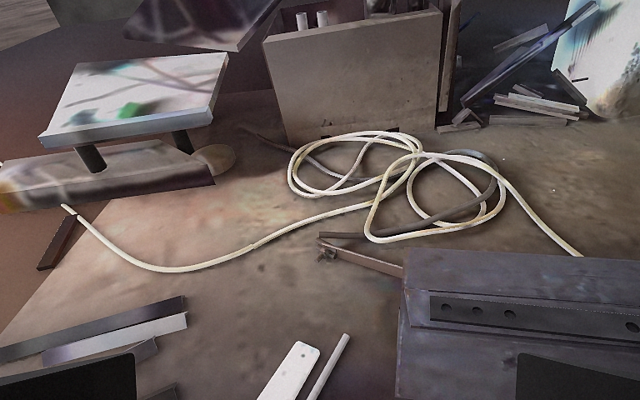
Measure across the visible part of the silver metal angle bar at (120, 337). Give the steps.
Real span ≈ 21.5 cm
Endpoints: (42, 359), (185, 319)
Span in the image = √((185 − 42)² + (359 − 319)²) = 148 px
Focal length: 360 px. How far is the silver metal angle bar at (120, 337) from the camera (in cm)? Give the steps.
Distance from the camera = focal length × real span / span in the image = 360 × 21.5 / 148 = 52.3 cm
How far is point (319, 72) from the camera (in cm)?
82.6
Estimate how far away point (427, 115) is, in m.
0.892
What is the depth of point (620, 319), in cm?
36.3
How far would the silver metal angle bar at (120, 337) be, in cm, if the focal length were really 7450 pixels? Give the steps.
Distance from the camera = focal length × real span / span in the image = 7450 × 21.5 / 148 = 1082.3 cm
